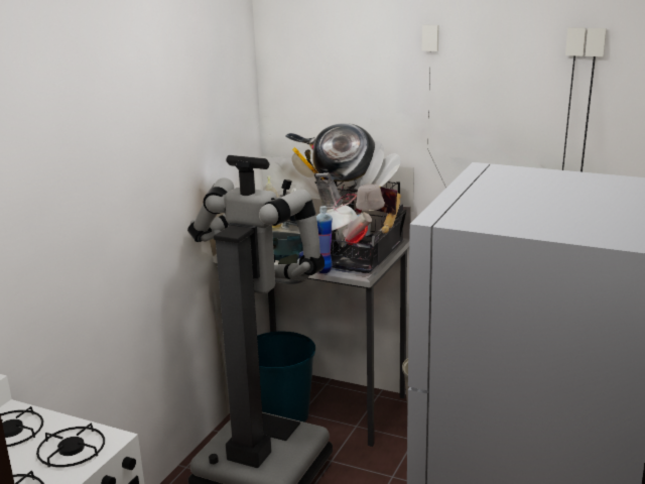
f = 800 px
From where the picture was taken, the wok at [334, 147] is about 358 centimetres away.
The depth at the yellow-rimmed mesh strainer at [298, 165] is 366 centimetres.
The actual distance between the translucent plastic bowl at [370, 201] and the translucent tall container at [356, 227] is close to 13 centimetres.
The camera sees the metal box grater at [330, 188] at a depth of 357 centimetres.
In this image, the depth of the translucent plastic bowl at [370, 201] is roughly 348 centimetres.
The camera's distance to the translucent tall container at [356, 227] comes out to 352 centimetres.
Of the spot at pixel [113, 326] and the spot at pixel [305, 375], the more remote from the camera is the spot at pixel [305, 375].
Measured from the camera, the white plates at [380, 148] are 358 centimetres away.
